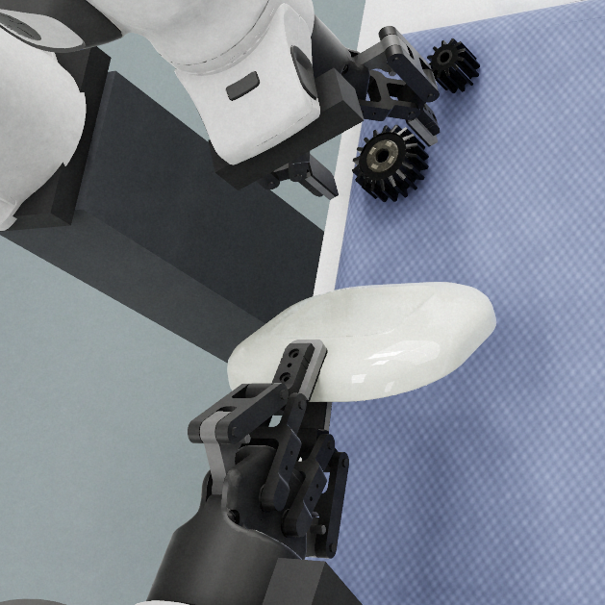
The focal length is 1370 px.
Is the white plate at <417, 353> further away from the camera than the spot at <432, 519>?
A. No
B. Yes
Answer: A
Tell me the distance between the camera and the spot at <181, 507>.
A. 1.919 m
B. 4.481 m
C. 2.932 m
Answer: A
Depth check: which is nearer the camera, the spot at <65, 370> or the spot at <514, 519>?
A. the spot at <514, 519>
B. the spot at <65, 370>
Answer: A
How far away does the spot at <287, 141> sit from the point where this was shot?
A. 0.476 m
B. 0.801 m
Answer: B
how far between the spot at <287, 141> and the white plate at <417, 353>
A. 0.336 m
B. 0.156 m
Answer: B
